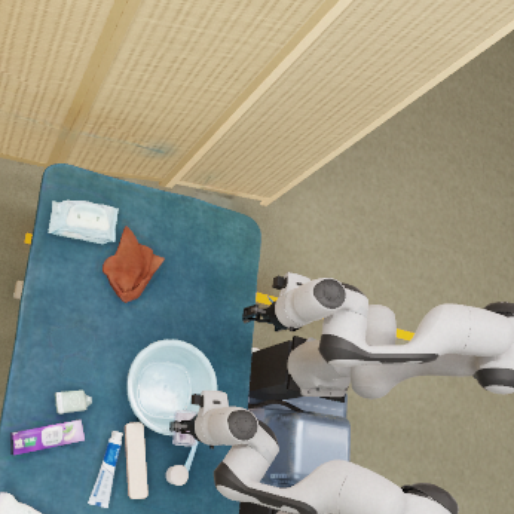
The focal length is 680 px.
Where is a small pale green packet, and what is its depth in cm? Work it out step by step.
Position in the image: (63, 406)
Endpoints: (54, 401), (92, 401)
Apparent span = 92 − 54 = 38 px
True span ≈ 10.5 cm
Distance = focal length × true span ÷ apparent span = 680 × 10.5 ÷ 38 = 187.9 cm
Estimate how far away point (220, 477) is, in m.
1.545
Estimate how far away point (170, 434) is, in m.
1.851
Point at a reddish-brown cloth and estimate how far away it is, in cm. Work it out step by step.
Position in the image: (119, 271)
Endpoints: (112, 255), (149, 280)
Apparent span = √((149 − 112)² + (280 − 255)²) = 45 px
True span ≈ 13.0 cm
Distance = focal length × true span ÷ apparent span = 680 × 13.0 ÷ 45 = 196.4 cm
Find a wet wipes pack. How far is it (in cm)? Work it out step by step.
Position in the image: (89, 214)
Endpoints: (52, 214), (115, 226)
Apparent span = √((115 − 52)² + (226 − 214)²) = 64 px
True span ≈ 18.5 cm
Distance = focal length × true span ÷ apparent span = 680 × 18.5 ÷ 64 = 196.6 cm
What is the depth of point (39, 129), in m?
2.472
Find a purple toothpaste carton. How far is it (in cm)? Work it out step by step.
Position in the image: (33, 441)
Endpoints: (10, 444), (82, 429)
Apparent span = √((82 − 10)² + (444 − 429)²) = 74 px
True span ≈ 19.0 cm
Distance = focal length × true span ÷ apparent span = 680 × 19.0 ÷ 74 = 174.6 cm
